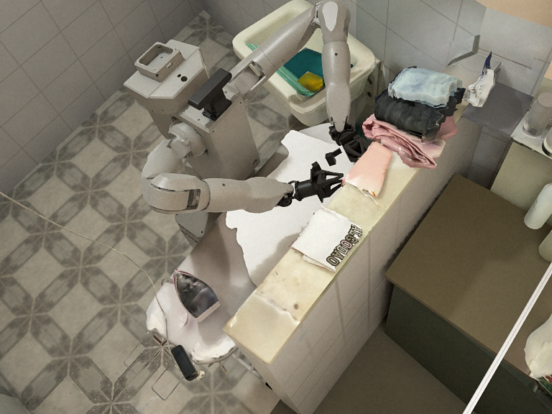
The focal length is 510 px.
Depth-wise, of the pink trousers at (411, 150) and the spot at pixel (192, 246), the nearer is the pink trousers at (411, 150).
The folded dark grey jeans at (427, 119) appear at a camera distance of 5.0 feet.
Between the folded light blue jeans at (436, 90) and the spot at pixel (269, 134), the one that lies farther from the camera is the spot at pixel (269, 134).
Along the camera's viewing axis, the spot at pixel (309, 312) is 4.7 feet out.
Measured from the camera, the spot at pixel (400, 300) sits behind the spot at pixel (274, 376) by 1.5 feet.
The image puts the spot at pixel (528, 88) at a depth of 5.8 feet.
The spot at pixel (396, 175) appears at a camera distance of 5.2 feet.
